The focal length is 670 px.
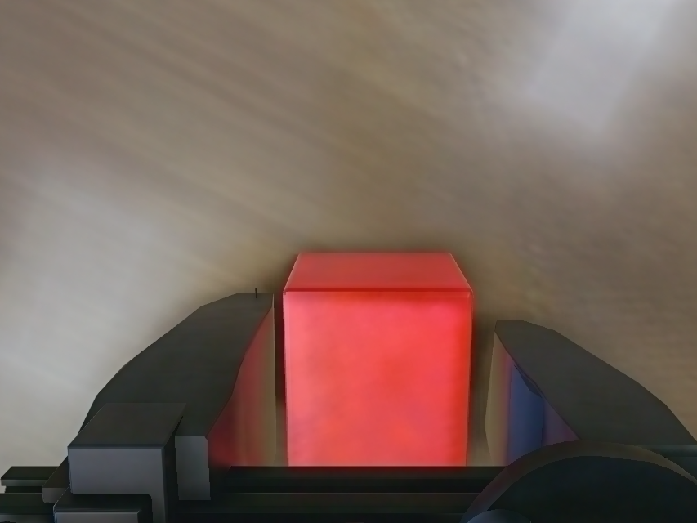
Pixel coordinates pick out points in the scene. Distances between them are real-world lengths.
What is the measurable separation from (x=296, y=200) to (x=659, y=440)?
7.6cm

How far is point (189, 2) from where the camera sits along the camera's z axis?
12.0 cm

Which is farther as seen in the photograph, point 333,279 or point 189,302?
point 189,302

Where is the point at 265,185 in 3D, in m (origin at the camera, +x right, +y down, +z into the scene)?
(-0.016, -0.014, 0.127)

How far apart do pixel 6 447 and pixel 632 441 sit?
12.3 cm

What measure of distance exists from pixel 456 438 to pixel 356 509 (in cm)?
3.3

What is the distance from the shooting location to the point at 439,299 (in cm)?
10.3

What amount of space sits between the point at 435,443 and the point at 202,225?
0.059m

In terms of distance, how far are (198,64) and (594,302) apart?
0.088 meters

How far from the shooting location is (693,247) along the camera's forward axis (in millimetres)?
128

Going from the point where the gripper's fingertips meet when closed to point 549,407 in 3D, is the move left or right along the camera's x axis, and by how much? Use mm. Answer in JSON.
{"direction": "right", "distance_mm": 20}

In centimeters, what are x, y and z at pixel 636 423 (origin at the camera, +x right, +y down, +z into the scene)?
(3.5, 2.0, 8.0)

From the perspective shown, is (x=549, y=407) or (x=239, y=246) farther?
(x=239, y=246)

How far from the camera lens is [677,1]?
0.118 metres

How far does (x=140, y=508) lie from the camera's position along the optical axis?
74mm

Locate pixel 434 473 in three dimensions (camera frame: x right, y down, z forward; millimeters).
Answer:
(11, 27, 86)

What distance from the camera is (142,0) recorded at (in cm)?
12.0

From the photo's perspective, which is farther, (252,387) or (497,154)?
(497,154)

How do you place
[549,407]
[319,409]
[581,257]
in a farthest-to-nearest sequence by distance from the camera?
[581,257], [319,409], [549,407]

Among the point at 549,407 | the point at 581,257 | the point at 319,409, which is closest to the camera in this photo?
the point at 549,407

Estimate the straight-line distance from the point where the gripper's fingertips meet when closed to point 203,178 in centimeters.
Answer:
5.0

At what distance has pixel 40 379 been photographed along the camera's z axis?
5.40 inches

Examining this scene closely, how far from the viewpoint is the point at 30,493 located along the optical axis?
83 millimetres

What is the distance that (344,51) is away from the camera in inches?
4.76

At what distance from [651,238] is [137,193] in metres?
0.098

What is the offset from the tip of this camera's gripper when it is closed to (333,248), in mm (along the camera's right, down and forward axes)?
(-9, -25, 3)
